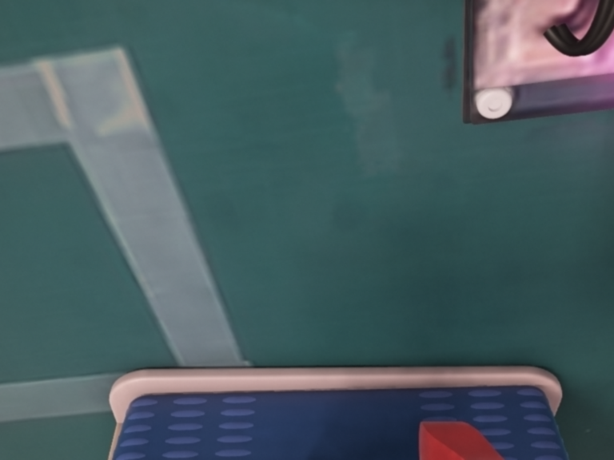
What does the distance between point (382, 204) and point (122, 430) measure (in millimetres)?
102

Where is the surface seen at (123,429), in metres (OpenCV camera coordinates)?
(-0.052, 0.057, 0.201)

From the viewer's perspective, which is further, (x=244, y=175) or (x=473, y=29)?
(x=244, y=175)

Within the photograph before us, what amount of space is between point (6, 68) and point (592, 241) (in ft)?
0.453

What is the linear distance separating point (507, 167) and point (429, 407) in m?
0.078

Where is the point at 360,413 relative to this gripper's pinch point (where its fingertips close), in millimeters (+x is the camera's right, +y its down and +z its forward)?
(8, 14, 66)

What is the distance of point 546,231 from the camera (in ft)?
0.552

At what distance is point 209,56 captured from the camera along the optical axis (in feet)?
0.452

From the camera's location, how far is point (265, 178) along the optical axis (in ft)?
0.520

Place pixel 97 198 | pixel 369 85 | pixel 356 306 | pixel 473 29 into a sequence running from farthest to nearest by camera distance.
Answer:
pixel 356 306 → pixel 97 198 → pixel 369 85 → pixel 473 29

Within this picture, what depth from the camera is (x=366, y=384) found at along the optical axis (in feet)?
0.670

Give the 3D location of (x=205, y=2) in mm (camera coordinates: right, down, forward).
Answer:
(-19, -42, 130)

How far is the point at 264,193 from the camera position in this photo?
0.161 metres

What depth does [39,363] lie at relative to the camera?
20.7 centimetres

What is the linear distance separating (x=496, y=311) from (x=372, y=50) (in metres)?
0.087

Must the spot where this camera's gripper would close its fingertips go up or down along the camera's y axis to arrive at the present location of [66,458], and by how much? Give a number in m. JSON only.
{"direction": "down", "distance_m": 0.040}

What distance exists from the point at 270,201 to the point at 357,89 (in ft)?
0.118

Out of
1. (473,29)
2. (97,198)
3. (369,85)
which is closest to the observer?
(473,29)

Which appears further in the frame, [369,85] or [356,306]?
[356,306]

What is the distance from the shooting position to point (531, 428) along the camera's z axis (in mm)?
191

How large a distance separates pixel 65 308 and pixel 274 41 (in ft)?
0.322

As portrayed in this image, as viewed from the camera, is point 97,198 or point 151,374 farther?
point 151,374

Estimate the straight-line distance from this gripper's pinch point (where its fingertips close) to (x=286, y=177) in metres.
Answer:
0.058

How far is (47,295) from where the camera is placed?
18.6 cm

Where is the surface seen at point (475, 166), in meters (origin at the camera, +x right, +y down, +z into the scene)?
(0.038, -0.014, 0.155)

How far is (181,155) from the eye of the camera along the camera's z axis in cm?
15.4

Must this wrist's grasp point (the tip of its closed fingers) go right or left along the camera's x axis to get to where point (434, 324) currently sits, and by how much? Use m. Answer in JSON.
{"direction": "right", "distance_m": 0.029}
